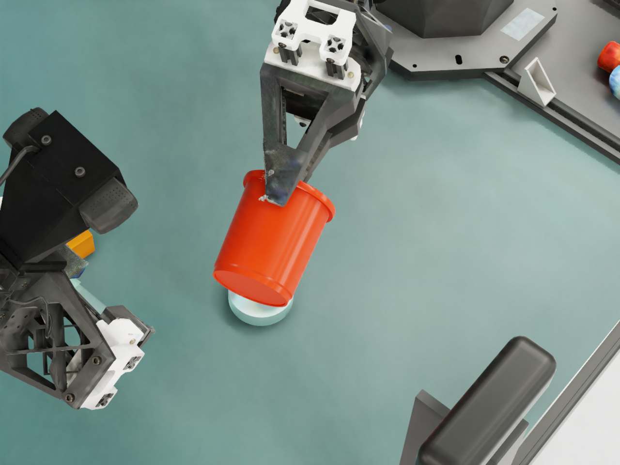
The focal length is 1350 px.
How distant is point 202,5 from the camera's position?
1.237m

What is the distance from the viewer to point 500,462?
0.697 meters

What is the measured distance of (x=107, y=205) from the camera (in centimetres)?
73.7

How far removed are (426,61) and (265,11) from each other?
0.161m

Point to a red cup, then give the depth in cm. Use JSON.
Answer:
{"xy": [255, 261], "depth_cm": 82.0}

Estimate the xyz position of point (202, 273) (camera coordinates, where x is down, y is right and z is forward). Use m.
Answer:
(0.033, -0.087, 1.086)

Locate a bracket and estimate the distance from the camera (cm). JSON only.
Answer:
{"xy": [535, 77], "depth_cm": 117.5}

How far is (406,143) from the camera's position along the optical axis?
3.823 ft

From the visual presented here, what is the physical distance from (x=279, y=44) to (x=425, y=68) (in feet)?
1.367

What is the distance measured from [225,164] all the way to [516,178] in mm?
249

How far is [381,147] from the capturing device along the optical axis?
116.2 cm

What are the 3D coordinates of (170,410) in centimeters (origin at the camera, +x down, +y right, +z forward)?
(13.5, -10.6, 102.1)

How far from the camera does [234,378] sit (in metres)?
1.039

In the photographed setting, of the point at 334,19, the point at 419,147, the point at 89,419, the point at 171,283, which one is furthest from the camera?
the point at 419,147

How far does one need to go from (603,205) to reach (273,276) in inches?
16.57

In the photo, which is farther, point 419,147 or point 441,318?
point 419,147

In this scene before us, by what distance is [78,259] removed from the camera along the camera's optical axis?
2.990 ft

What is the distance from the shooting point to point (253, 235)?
0.826 metres

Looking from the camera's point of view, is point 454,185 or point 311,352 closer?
point 311,352
